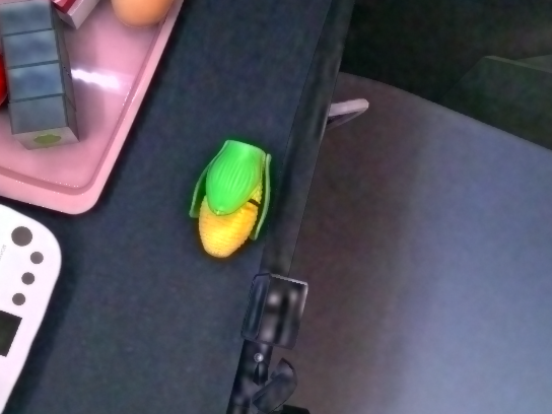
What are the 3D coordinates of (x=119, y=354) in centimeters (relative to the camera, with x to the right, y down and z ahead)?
(-10.9, 10.2, 42.8)

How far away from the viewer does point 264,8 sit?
48.6 centimetres

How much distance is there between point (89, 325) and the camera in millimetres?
430

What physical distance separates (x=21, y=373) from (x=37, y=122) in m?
0.171

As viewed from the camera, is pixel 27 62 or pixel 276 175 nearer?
pixel 27 62

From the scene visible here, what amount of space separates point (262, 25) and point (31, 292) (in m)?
0.252

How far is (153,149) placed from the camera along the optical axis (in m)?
0.458

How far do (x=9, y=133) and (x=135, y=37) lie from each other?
11.4cm

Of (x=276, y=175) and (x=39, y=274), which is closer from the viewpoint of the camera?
(x=39, y=274)

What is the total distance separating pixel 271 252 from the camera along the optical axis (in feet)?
1.487

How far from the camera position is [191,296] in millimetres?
441

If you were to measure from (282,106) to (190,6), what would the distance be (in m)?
0.100

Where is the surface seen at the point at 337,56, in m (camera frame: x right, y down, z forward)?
(0.044, -0.109, 0.486)

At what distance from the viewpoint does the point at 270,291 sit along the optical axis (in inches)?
15.52

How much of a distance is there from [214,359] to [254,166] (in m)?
0.136

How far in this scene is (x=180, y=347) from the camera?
1.421ft

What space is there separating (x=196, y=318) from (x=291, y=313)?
79mm

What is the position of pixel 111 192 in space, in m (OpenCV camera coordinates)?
(-0.118, -0.010, 0.449)

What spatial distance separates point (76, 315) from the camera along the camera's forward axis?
43.0 centimetres

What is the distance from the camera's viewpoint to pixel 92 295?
43.4 centimetres
